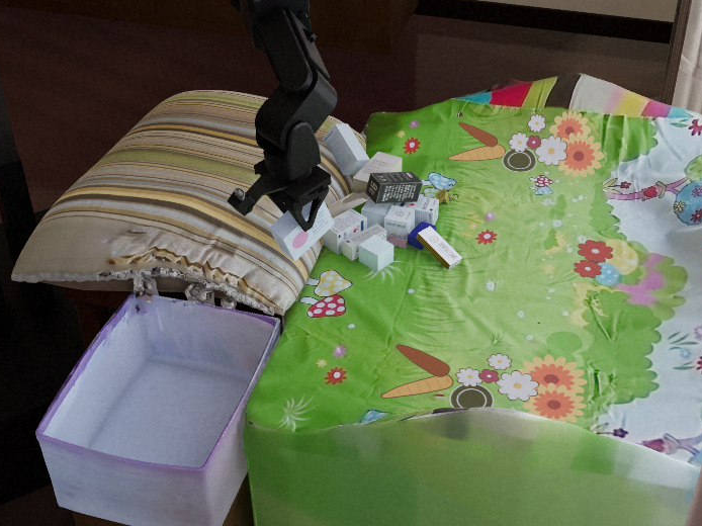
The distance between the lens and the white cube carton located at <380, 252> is 1.6 m.
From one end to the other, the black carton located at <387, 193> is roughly 0.1 m.
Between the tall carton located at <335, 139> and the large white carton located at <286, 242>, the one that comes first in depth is the large white carton.
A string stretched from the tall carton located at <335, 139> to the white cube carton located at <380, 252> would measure 0.3 m.
